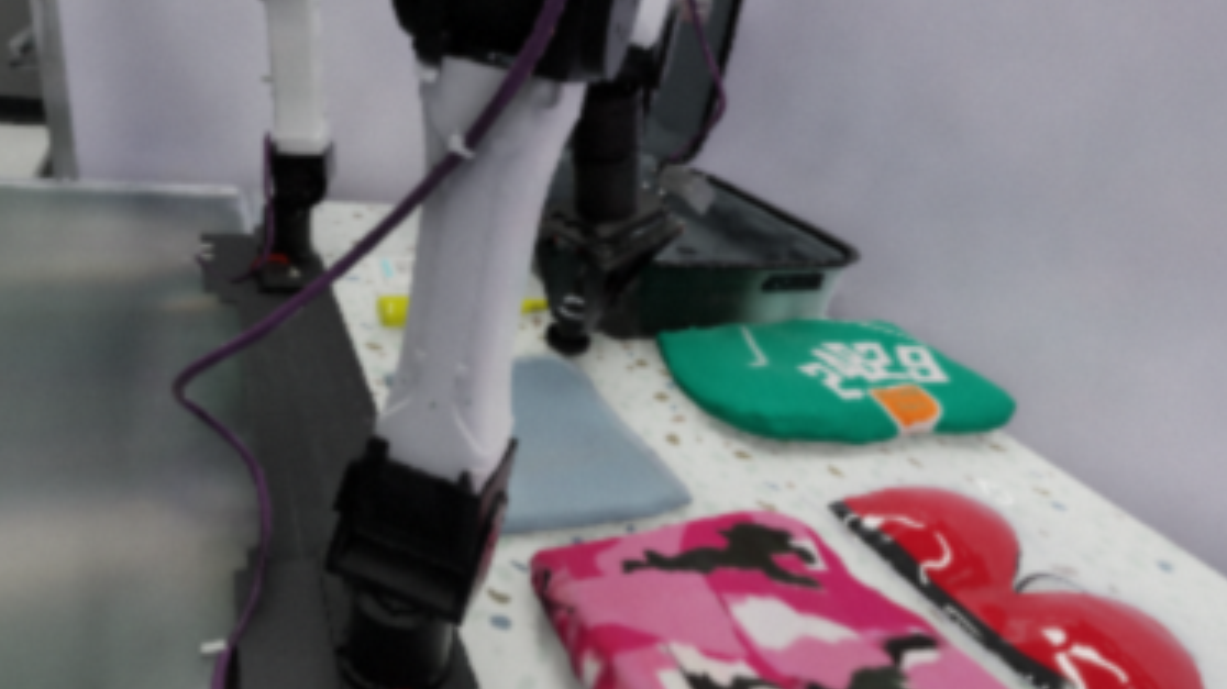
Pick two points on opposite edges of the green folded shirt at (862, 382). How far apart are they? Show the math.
Actual span ≈ 38.2 cm
Edge pixels: (670, 373), (1005, 389)
Span in the image = √((1005 − 670)² + (389 − 373)²) = 335 px
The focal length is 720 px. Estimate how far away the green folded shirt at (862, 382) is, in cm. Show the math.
Distance = focal length × actual span ÷ span in the image = 720 × 38.2 ÷ 335 = 82.1 cm
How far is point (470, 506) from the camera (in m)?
0.353
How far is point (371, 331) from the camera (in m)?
0.802
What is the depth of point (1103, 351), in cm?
76.5
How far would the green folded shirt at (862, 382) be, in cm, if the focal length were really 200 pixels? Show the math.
Distance = focal length × actual span ÷ span in the image = 200 × 38.2 ÷ 335 = 22.8 cm
